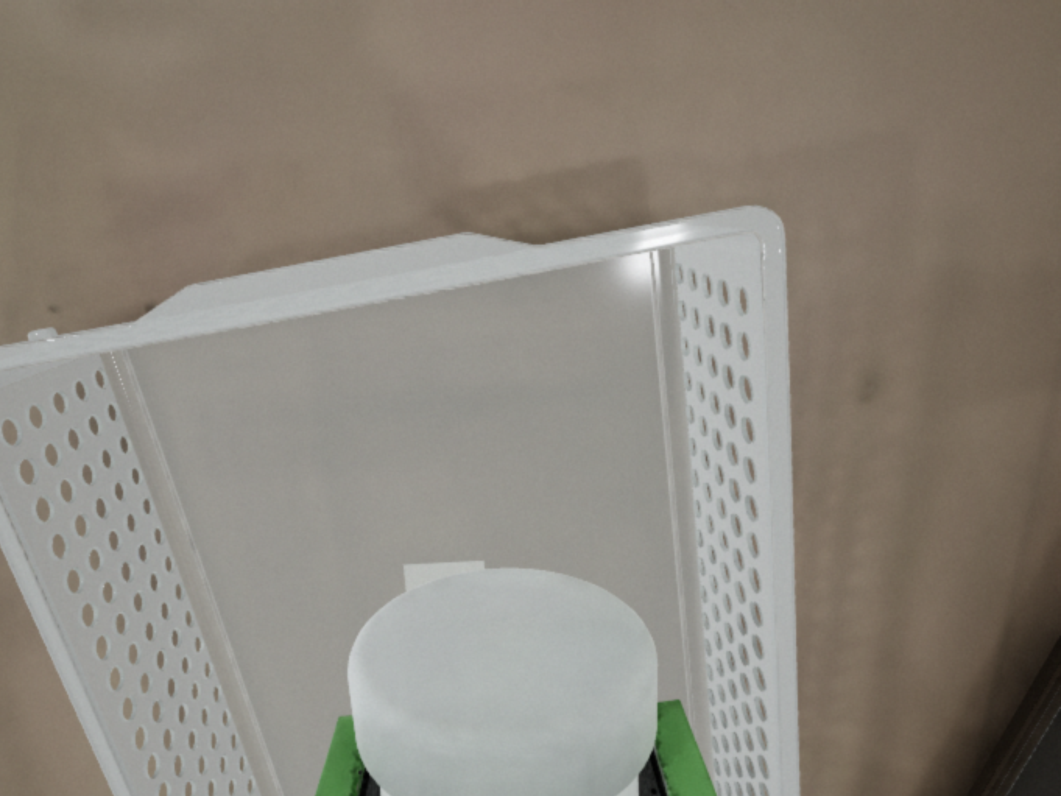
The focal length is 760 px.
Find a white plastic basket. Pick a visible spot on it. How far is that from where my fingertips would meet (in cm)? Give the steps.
Where the fingertips would meet: at (507, 745), depth: about 15.2 cm
White plastic basket: at (327, 489), depth: about 28.1 cm
Forward = object depth - fingertip depth = 28.1 - 15.2 = 12.9 cm
Right of the fingertips: about -5.9 cm
Down from the fingertips: about -4.4 cm
Straight-line distance = sqrt(forward^2 + right^2 + down^2) = sqrt(12.9^2 + (-5.9)^2 + (-4.4)^2) = 14.9 cm
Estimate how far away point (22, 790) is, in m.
0.34
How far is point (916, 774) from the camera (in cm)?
33.1
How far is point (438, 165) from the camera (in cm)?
24.1
